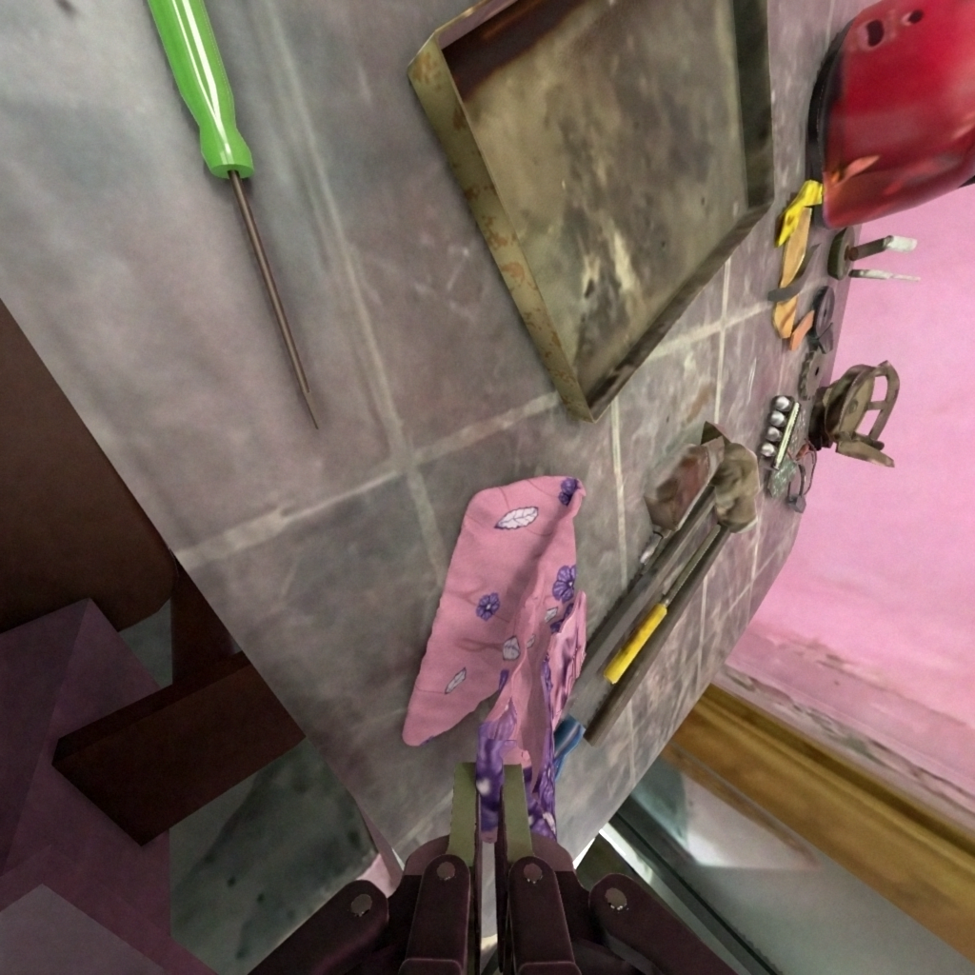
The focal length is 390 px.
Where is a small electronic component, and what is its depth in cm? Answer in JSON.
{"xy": [777, 444], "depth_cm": 41.2}
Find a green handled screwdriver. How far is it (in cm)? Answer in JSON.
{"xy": [213, 103], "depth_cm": 9.3}
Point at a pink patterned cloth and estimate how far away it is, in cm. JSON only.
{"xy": [511, 529], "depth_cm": 19.2}
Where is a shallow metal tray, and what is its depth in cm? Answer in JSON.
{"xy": [590, 234], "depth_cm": 19.0}
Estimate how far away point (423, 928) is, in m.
0.082
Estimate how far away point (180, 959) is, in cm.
14.7
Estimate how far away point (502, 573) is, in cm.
19.3
